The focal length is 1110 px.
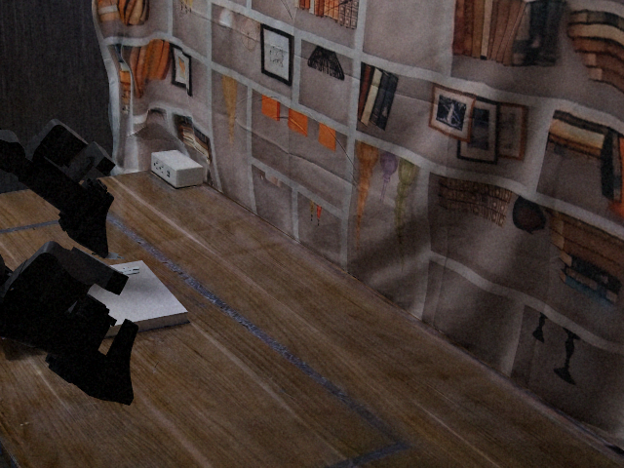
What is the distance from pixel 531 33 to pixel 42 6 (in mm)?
2455

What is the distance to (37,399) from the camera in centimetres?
163.9

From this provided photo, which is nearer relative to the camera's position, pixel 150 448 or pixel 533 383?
pixel 150 448

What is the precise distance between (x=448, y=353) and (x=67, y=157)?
2.326 feet

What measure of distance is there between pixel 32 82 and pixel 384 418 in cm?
247.9

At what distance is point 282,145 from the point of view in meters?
2.18

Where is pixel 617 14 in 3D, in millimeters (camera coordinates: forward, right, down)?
(1450, 401, -288)

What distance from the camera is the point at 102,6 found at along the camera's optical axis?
8.428 ft

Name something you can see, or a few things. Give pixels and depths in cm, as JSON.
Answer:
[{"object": "white power outlet box", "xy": [168, 168], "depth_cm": 251.3}]

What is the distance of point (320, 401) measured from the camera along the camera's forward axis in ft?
5.43

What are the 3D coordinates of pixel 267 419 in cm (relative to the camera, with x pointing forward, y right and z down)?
(160.4, -6.4, 27.0)

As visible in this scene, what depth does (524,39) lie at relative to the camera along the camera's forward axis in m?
1.58

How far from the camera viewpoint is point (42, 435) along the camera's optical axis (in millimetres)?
1549

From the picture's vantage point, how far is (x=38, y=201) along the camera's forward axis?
2.40 meters

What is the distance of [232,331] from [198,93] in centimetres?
75.7

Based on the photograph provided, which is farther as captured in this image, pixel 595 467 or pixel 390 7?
pixel 390 7

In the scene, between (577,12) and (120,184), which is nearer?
(577,12)

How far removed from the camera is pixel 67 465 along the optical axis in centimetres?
148.3
